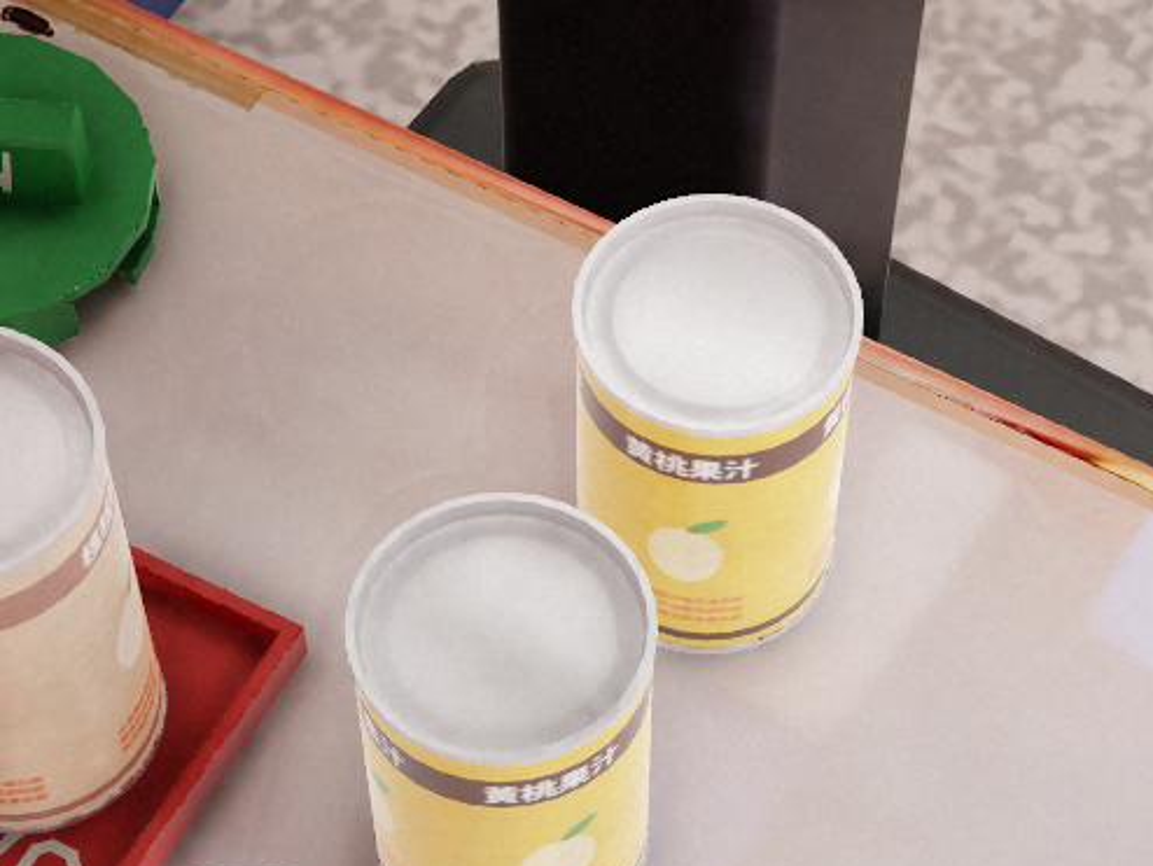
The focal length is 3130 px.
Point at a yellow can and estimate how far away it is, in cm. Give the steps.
Pixel: (741, 341)
Opposite edges: (577, 423), (847, 423)
Size in pixels = 847 - 577 = 270 px
Physical size: about 5.9 cm
Distance = focal length * physical size / size in pixels = 3130 * 5.9 / 270 = 68.4 cm
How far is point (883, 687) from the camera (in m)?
0.73
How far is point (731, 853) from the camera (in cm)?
70.3
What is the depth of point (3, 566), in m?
0.60
